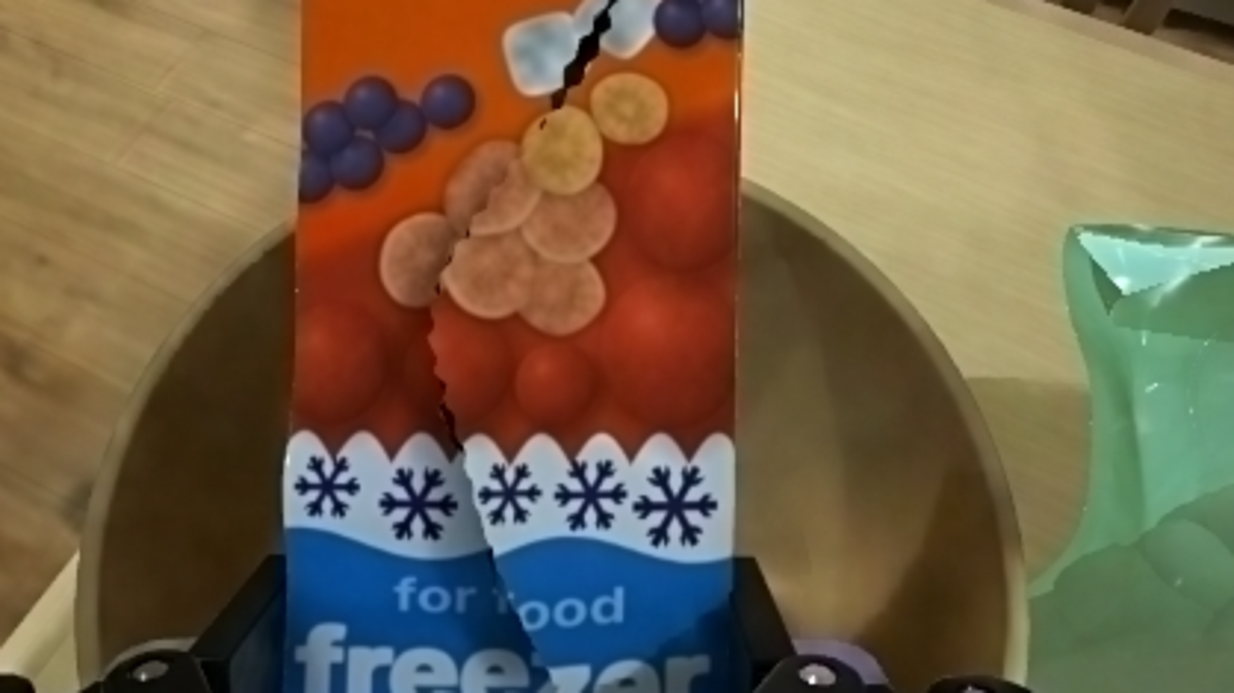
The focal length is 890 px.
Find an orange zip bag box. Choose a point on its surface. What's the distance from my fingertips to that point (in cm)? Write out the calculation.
Where the fingertips would meet: pixel (513, 587), depth ≈ 17.2 cm
Orange zip bag box: pixel (553, 367), depth ≈ 14.2 cm
Forward = object depth − fingertip depth = 14.2 − 17.2 = -3.0 cm
Right of the fingertips ≈ 0.8 cm
Down from the fingertips ≈ -4.5 cm
Straight-line distance = √(forward² + right² + down²) = √((-3.0)² + 0.8² + (-4.5)²) = 5.5 cm
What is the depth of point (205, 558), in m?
0.294
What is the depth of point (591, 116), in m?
0.147
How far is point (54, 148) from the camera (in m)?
1.433
